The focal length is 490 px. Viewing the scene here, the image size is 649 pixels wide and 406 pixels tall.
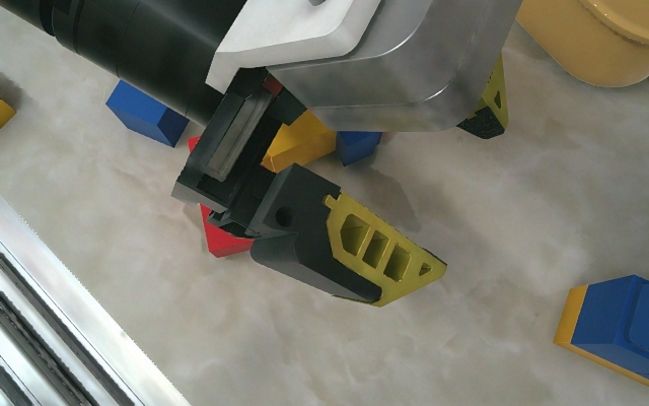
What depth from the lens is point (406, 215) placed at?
0.28 metres

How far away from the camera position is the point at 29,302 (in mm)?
285

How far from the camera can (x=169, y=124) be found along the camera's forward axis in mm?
275

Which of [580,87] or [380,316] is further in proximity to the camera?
[580,87]

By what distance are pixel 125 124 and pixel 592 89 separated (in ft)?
0.92

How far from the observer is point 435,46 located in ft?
0.27

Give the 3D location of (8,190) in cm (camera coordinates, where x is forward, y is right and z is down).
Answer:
(28.5, -18.2, -0.7)

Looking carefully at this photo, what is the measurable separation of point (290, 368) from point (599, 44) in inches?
9.32

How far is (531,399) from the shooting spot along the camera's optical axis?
9.98 inches

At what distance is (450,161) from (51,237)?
9.11 inches

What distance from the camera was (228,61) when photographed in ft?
0.36

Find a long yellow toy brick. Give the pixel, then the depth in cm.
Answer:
(562, 329), 25.7 cm

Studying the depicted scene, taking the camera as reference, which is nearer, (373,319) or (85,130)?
(373,319)

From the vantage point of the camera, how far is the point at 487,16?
90 millimetres

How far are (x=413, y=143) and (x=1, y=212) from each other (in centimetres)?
25.2

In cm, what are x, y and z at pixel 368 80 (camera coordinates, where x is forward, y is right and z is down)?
(8.9, 0.8, -2.2)

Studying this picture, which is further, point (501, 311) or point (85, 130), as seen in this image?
point (85, 130)

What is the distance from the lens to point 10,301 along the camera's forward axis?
0.28 metres
